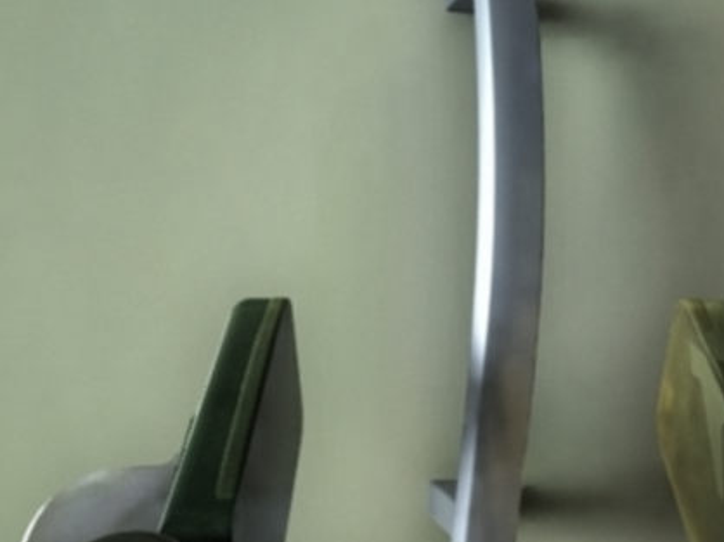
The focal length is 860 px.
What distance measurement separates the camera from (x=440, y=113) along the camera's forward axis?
149 mm

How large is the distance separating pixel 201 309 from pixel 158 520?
0.07 metres

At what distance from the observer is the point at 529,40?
126 mm

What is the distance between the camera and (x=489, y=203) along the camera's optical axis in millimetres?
121

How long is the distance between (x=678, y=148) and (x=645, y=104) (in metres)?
0.01

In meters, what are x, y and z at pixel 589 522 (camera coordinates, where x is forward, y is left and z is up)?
(0.149, -0.040, -0.044)

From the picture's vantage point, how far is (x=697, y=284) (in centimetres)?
15.4

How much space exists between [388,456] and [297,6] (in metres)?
0.08

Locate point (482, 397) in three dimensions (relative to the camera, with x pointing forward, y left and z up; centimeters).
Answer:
(12.2, -1.7, -1.8)

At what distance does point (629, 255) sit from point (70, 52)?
0.331ft

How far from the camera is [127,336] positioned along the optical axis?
140 mm

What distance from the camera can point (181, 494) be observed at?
7.6 centimetres

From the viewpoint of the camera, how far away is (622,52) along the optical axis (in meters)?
0.15

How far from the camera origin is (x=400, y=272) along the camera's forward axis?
0.482 feet

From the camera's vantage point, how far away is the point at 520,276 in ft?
0.40

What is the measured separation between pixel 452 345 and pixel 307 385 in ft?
0.08

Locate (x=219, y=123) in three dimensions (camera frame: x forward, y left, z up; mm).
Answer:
(144, 23, 24)
